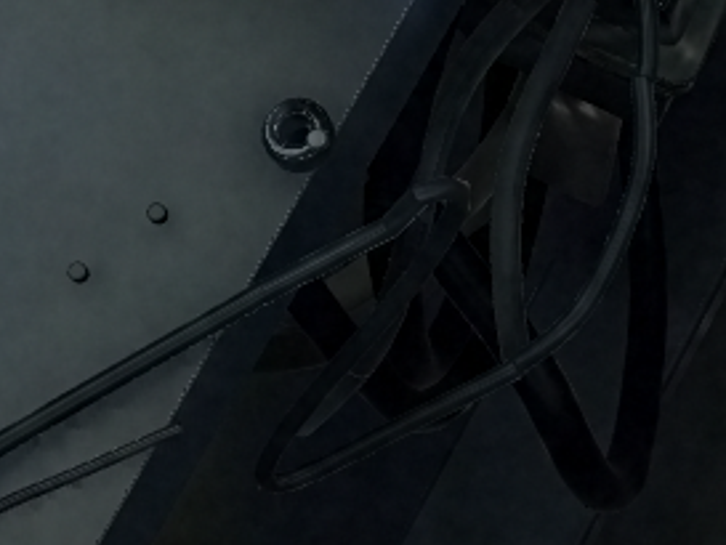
The distance from the camera to the coiled cable at column 567, row 458 comes out to 0.393 m.
The distance of the small black cylinder at column 299, row 115 from the surface at column 317, row 325 is about 0.099 m.
The depth of the small black cylinder at column 299, row 115 is 0.320 m.
